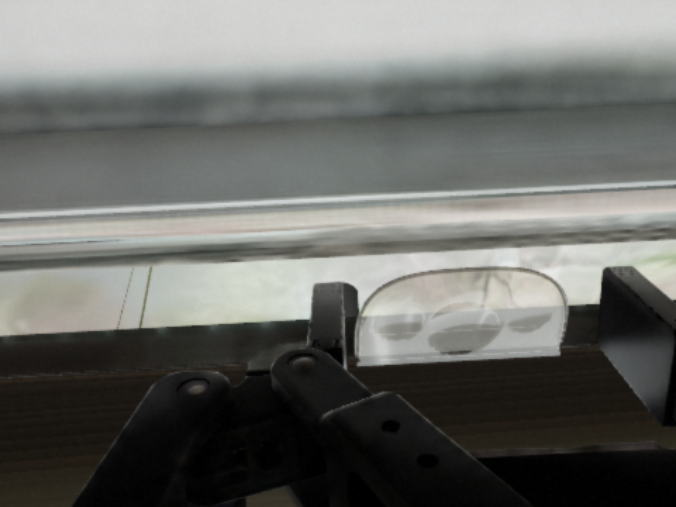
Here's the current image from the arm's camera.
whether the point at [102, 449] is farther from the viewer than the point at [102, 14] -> no
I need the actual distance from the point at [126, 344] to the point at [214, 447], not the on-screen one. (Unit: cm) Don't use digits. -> eight centimetres
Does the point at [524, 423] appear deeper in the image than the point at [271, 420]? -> yes
